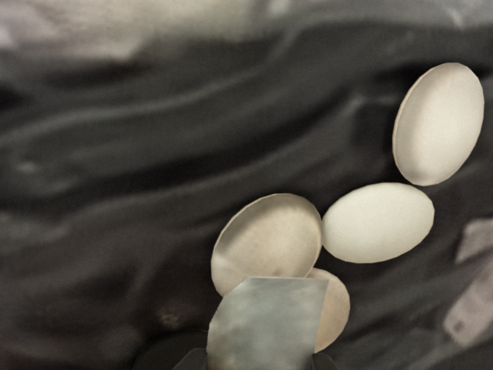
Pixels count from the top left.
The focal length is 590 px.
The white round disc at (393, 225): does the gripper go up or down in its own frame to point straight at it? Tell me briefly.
It's down in the gripper's frame.

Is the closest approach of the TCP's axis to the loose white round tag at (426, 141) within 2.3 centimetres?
nope

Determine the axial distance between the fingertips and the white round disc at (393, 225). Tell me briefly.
Around 11.1 centimetres to go.

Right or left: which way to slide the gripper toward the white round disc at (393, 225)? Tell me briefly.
Going by the photo, right.

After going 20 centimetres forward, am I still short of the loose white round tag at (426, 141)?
nope

